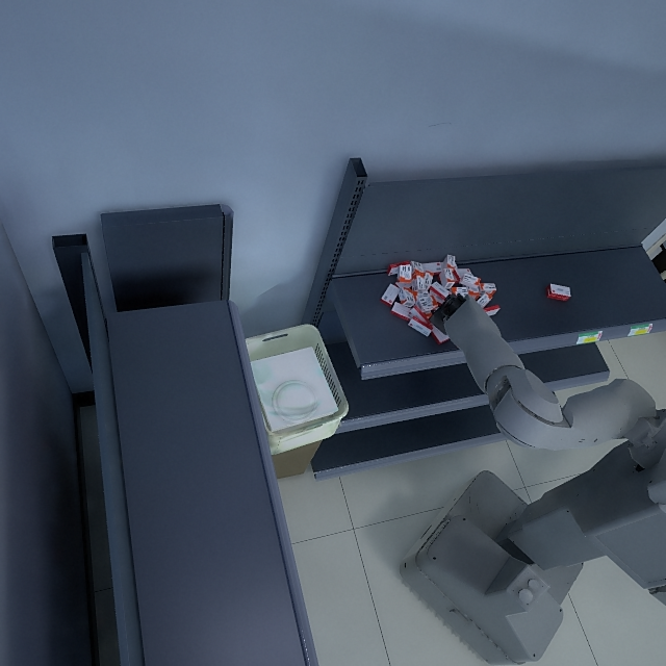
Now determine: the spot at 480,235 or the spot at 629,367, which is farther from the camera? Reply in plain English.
The spot at 629,367 sits farther back.
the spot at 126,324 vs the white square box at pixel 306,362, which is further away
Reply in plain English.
The more distant is the white square box at pixel 306,362.
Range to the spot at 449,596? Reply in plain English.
I'd say 2.06 m.
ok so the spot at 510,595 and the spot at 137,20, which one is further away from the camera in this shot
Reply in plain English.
The spot at 510,595, by depth.
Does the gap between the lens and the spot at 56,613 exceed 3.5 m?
No.
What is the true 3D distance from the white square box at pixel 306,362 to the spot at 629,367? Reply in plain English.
My estimate is 1.94 m.
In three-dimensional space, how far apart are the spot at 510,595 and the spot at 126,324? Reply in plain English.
Best guess: 1.32 m.
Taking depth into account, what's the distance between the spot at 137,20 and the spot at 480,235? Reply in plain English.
My estimate is 1.14 m.
